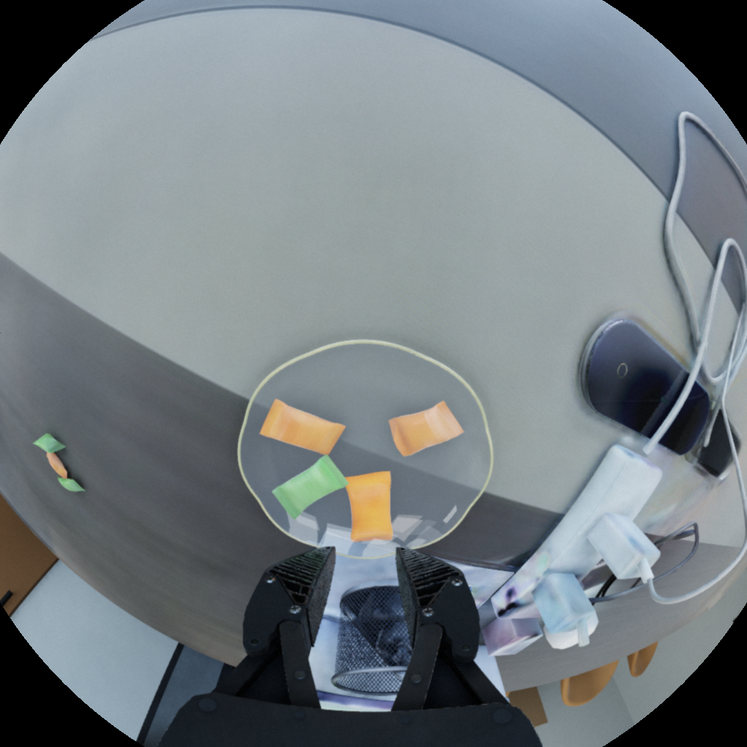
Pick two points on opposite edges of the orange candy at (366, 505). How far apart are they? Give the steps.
Real size ≈ 2.7 cm
Edges: (350, 507), (390, 503)
Size in the image = √((390 - 350)² + (507 - 503)²) = 40 px
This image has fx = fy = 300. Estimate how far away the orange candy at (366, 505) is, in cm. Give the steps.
Depth = focal length × real size / size in the image = 300 × 2.7 / 40 = 20.2 cm
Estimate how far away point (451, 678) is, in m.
0.060
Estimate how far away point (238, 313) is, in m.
0.171
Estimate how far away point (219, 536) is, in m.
0.223
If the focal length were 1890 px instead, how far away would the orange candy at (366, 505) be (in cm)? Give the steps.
Depth = focal length × real size / size in the image = 1890 × 2.7 / 40 = 127.6 cm
